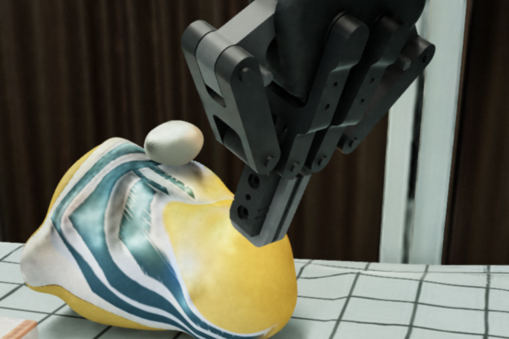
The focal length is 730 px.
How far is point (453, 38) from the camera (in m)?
0.54
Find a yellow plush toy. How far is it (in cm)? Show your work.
Pixel: (151, 211)
Edge pixels: (61, 180), (295, 304)
Span in the image = √((295 - 61)² + (304 - 180)²) = 265 px
True span ≈ 15.5 cm
Distance = focal length · true span / span in the image = 730 · 15.5 / 265 = 42.7 cm
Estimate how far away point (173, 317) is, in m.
0.42
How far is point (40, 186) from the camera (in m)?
0.76
